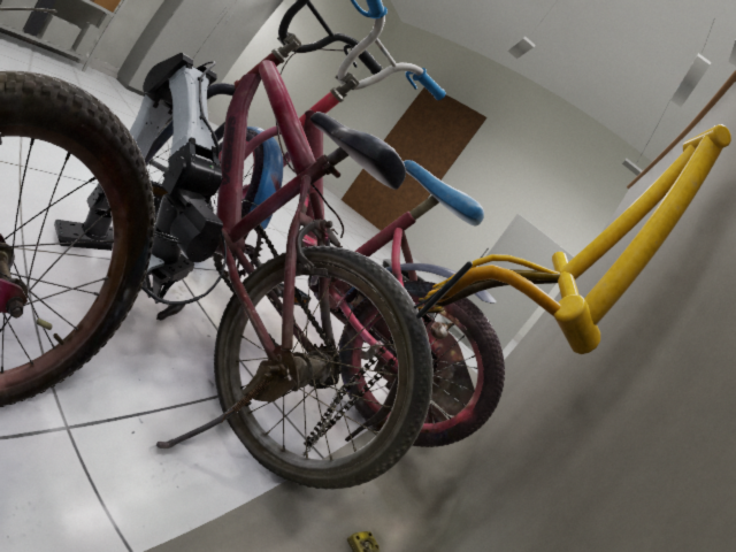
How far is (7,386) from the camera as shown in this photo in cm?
26.1

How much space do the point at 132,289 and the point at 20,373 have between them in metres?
0.197

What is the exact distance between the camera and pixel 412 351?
0.447 metres

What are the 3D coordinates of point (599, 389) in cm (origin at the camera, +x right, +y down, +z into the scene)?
(34.7, 17.0, 44.1)

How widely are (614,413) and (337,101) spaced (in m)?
0.824

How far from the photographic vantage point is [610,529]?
0.599ft

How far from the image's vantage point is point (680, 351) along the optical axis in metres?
0.282

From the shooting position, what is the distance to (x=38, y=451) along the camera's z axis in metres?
0.260

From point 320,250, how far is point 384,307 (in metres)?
0.132

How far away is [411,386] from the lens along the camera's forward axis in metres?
0.439

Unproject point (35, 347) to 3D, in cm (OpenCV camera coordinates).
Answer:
(-49.3, 10.6, 36.1)

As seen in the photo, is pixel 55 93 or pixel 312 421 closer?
pixel 55 93

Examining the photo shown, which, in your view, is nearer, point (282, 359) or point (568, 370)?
point (282, 359)

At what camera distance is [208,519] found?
1.185 feet

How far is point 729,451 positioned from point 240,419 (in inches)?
24.73

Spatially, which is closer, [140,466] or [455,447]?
[140,466]

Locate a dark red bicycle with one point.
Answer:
(354, 269)

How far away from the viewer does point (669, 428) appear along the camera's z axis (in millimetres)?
212
